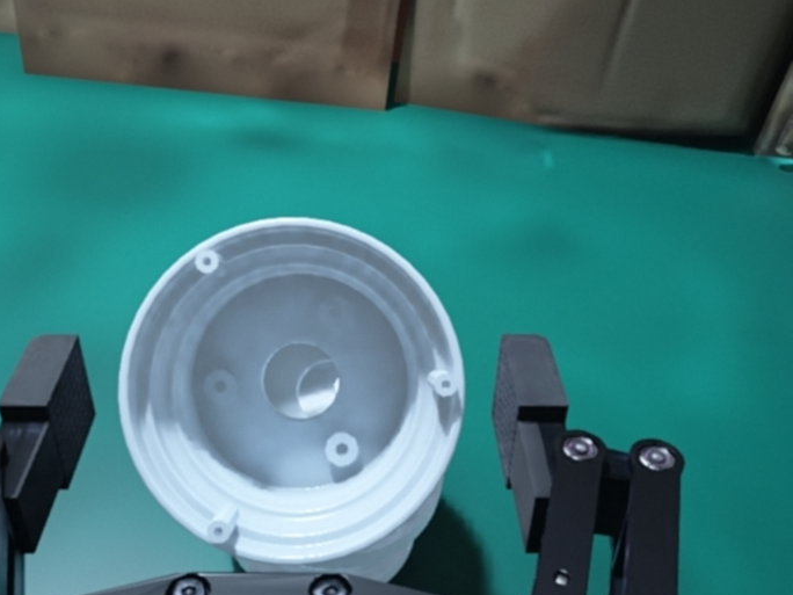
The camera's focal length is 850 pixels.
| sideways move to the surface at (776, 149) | Right by 8.5 in. |
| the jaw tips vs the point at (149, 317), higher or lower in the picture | Lower. |
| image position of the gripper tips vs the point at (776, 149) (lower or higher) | Lower. |
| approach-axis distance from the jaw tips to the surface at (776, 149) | 10.4 in. |
